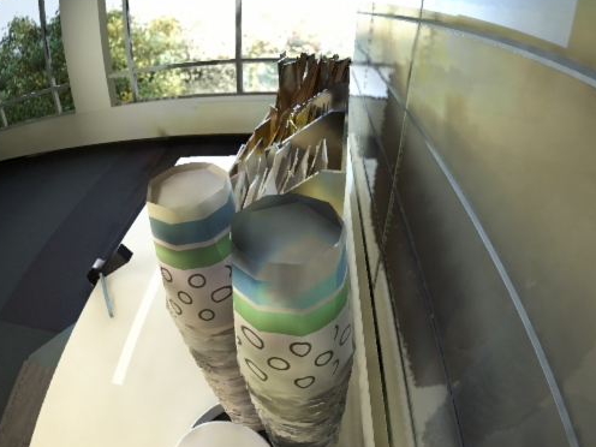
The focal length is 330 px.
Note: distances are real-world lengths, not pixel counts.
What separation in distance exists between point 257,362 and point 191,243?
0.280 ft

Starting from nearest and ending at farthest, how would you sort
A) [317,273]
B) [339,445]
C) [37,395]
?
[317,273] → [339,445] → [37,395]

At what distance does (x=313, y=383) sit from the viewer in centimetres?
19.2

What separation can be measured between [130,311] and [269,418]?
512mm

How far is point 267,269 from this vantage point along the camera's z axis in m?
0.14

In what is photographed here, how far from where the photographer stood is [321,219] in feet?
0.58

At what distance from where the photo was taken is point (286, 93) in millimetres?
575

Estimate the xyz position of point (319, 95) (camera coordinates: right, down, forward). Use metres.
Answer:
(0.030, -0.214, 0.528)

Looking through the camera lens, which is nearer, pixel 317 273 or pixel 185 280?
pixel 317 273

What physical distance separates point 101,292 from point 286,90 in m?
0.59

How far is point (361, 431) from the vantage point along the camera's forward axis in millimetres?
430

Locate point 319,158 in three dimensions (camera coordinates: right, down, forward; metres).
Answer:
(0.024, -0.078, 0.387)

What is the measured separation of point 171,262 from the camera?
0.22 meters

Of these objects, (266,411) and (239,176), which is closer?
(266,411)

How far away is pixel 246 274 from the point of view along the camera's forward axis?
153mm

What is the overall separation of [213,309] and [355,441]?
13.71 inches

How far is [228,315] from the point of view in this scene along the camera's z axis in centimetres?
25.0

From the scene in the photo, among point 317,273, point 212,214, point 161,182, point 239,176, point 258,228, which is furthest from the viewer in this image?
point 239,176

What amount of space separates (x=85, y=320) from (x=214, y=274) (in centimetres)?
58.7

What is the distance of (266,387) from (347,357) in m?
0.06

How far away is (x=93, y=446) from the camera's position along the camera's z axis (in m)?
0.40

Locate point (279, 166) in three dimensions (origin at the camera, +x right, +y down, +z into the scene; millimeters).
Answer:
(-23, -67, 388)
